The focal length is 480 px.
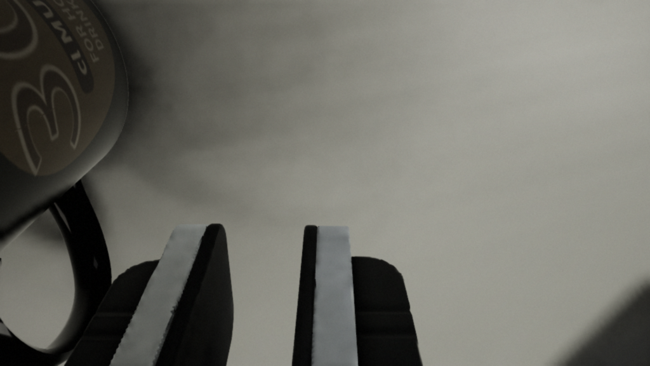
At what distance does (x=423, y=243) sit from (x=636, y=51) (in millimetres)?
104

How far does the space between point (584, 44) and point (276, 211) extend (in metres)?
0.129

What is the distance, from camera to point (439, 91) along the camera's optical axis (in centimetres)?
17.5

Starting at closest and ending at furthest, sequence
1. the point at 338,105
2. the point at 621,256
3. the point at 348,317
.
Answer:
1. the point at 348,317
2. the point at 338,105
3. the point at 621,256

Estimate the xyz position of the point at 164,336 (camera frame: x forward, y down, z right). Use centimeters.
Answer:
(5.0, 1.6, -1.7)

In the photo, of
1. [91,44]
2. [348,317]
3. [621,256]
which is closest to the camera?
[348,317]

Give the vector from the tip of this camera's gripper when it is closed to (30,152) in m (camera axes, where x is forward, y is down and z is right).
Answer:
(0.043, -0.022, -0.065)

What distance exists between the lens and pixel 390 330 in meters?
0.057

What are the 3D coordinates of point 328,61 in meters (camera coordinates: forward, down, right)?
(0.171, -0.043, 0.001)

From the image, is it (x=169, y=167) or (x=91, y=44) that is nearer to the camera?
(x=91, y=44)

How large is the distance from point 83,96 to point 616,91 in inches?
7.08

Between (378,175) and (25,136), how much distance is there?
0.120m

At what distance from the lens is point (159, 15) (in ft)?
0.543

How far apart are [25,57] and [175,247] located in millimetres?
90

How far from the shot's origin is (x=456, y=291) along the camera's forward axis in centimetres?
21.5

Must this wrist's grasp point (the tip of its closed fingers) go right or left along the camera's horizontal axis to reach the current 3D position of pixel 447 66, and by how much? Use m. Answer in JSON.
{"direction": "right", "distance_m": 0.052}

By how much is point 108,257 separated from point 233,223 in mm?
50

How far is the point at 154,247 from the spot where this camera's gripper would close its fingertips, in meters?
0.149

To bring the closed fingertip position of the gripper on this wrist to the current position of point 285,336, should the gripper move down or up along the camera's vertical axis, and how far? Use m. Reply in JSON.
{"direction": "down", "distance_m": 0.059}

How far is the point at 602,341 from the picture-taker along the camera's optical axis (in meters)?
0.226

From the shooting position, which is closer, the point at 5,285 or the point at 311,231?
the point at 311,231

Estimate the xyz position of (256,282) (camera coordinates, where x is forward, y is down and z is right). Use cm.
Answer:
(21.6, 4.5, -3.1)

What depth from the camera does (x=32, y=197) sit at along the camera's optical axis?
0.413 ft

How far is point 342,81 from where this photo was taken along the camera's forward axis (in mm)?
174

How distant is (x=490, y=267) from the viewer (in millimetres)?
209

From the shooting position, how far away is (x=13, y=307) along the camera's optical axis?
0.228m

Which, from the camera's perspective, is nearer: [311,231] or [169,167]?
[311,231]
